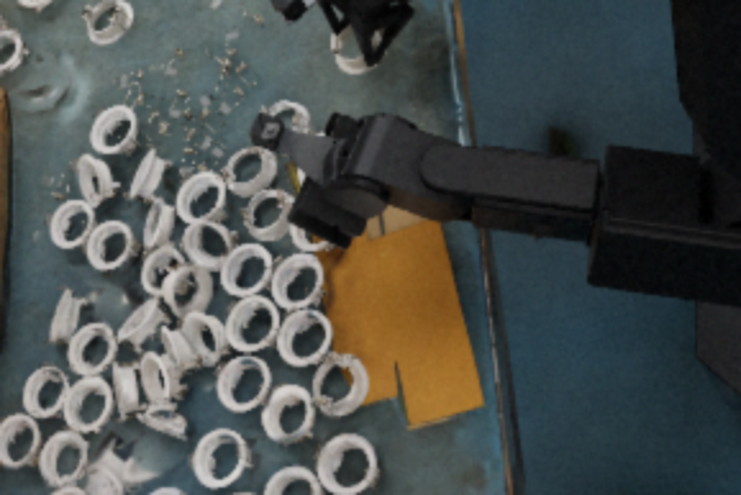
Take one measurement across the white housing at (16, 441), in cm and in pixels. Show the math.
True span ~ 6.1 cm
Edges: (16, 415), (16, 469)
Apparent span = 469 - 415 = 54 px
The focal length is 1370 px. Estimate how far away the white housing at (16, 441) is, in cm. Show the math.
Distance = focal length * true span / apparent span = 1370 * 6.1 / 54 = 154.8 cm
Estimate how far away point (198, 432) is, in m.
1.45
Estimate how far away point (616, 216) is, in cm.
111.7
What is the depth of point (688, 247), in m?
1.11
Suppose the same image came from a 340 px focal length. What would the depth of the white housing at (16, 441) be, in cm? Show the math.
Distance = focal length * true span / apparent span = 340 * 6.1 / 54 = 38.4 cm
